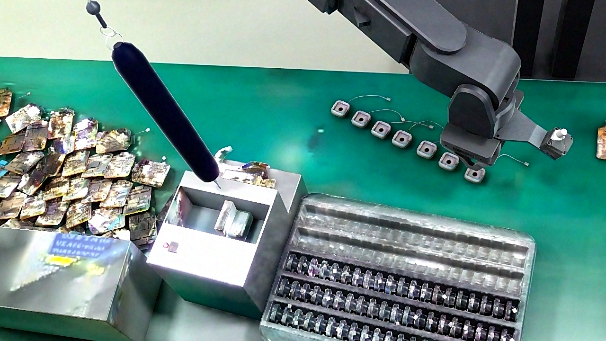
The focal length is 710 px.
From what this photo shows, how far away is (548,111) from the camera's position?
1.02 metres

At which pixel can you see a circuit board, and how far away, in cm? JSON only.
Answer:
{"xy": [41, 131], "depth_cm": 115.2}

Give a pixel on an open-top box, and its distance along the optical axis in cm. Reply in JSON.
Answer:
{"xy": [204, 242], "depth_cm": 85.5}

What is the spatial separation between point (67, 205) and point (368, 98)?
0.49m

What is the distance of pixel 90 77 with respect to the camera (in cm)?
120.8

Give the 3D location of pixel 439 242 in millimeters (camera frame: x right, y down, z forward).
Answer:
(177, 94, 926)

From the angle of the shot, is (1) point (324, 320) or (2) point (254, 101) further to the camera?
(2) point (254, 101)

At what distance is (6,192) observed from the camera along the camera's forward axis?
1093mm

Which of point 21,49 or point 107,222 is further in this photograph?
point 21,49

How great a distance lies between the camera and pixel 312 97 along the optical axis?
1107 millimetres

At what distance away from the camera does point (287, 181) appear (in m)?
0.95

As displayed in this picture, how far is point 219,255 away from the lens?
0.84 metres

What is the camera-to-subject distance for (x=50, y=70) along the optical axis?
123.2cm

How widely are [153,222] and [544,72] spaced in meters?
1.03

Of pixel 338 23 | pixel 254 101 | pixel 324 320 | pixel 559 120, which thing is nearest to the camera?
pixel 324 320

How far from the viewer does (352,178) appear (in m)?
1.03

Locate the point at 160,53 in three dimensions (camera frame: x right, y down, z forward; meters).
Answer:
(-0.443, -0.362, 2.209)

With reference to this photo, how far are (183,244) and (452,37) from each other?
0.39 meters

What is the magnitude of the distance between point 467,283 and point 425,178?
18.5cm
